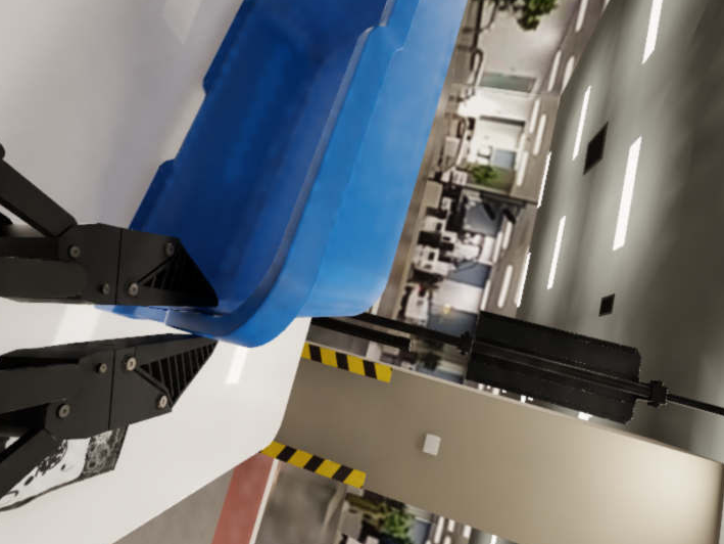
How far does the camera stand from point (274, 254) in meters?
0.285

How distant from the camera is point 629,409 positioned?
1653mm

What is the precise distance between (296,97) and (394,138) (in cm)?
22.5

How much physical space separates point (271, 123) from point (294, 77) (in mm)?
55

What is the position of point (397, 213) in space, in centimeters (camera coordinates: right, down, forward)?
(1.7, -2.8, 19.3)

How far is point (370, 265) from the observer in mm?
175

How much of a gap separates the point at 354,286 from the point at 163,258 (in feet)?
0.238

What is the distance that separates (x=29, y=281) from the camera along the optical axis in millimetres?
85

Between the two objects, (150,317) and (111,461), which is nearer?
(150,317)

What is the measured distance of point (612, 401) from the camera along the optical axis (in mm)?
1669

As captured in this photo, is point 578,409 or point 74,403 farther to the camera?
point 578,409

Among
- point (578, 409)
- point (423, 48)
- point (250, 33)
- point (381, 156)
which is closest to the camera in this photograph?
point (381, 156)

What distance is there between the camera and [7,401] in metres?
0.079

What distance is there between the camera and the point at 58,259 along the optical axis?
94mm

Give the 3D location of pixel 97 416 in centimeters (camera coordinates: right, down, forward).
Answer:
(-7.0, 3.8, 10.5)

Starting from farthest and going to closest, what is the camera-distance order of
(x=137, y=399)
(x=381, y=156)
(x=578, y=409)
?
(x=578, y=409) → (x=381, y=156) → (x=137, y=399)

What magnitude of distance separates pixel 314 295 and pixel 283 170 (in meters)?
0.216

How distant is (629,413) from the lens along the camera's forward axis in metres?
1.650

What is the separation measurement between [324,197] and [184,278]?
64 millimetres

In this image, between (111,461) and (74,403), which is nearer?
(74,403)

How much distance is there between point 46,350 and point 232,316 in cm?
4.8

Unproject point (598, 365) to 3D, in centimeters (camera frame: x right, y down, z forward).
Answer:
(101.0, 39.9, 170.6)

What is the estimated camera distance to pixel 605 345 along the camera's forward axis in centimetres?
171.2
